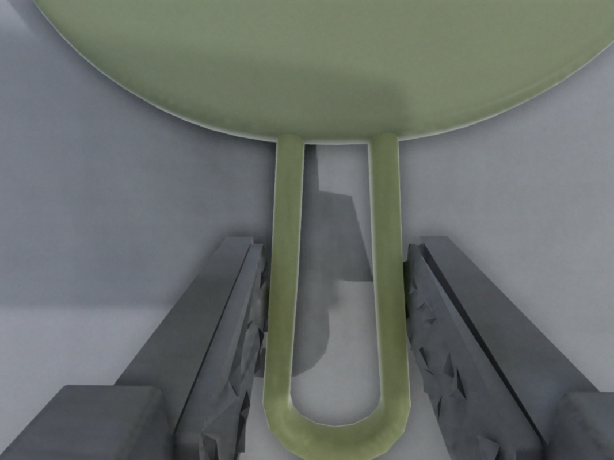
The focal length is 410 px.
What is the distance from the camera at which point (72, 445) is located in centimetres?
2.4

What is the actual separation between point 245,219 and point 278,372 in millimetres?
32

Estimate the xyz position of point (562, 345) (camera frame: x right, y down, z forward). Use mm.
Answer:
(51, 23, 82)

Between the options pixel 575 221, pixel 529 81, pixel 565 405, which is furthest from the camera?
pixel 575 221

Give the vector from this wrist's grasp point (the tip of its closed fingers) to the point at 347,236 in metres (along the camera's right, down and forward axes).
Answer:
(0.003, -0.008, 0.014)

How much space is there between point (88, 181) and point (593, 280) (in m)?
0.104

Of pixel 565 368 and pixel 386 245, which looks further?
pixel 386 245

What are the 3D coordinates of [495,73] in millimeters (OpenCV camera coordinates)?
(27, -23, 59)

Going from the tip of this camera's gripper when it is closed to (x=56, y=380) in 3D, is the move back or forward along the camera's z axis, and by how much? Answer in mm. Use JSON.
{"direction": "forward", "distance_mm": 18}

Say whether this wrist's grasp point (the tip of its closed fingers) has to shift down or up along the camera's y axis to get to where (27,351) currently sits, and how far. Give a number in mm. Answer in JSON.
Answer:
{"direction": "down", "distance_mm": 17}

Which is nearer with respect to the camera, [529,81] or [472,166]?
[529,81]

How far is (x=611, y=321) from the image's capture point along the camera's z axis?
82mm

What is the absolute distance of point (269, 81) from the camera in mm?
60

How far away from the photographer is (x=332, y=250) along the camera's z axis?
0.083 metres

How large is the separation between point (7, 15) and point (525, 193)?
0.110 m

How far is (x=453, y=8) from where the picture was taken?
0.058 m

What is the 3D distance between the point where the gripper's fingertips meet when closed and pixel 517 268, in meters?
0.040

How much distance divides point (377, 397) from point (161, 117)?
72 millimetres

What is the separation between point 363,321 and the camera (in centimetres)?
8.3

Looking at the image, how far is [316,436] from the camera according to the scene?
6.6cm

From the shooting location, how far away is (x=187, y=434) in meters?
0.031

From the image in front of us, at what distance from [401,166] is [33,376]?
0.292ft

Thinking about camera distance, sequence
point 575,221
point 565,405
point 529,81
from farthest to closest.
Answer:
point 575,221
point 529,81
point 565,405

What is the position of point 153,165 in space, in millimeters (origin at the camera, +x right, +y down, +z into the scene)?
(-31, -13, 83)

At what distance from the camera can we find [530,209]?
0.081 metres

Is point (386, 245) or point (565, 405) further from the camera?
point (386, 245)

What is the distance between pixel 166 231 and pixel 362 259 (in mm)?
41
